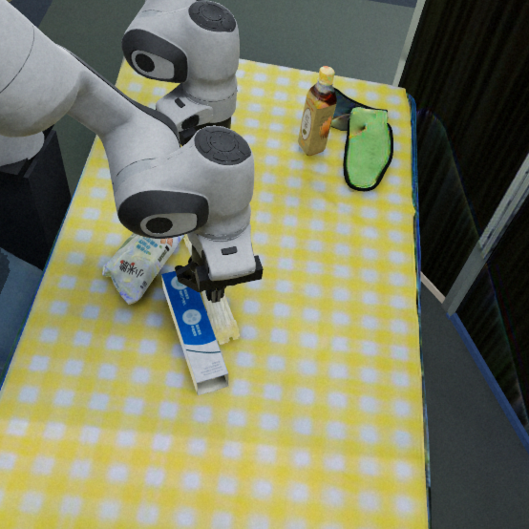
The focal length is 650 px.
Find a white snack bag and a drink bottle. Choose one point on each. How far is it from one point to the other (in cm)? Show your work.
White snack bag: pixel (138, 259), depth ≈ 114.8 cm
Drink bottle: pixel (309, 140), depth ≈ 136.7 cm
Gap in the image plane ≈ 39.2 cm
Depth gap = 136.7 - 114.8 = 21.9 cm
Straight-line distance = √(gap in the image plane² + depth gap²) = √(39.2² + 21.9²) = 44.9 cm
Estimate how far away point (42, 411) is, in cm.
100.4
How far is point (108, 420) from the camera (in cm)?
100.8
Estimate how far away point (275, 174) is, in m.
1.365
